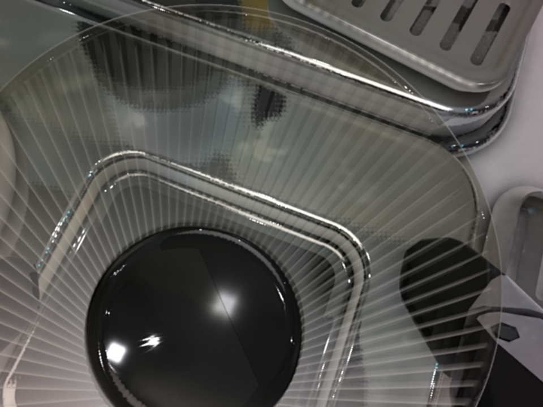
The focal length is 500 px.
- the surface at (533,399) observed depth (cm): 7.8
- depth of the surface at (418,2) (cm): 20.3
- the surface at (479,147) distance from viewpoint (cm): 21.8
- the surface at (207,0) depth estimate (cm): 20.8
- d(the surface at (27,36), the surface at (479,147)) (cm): 19.2
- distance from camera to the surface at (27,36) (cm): 19.4
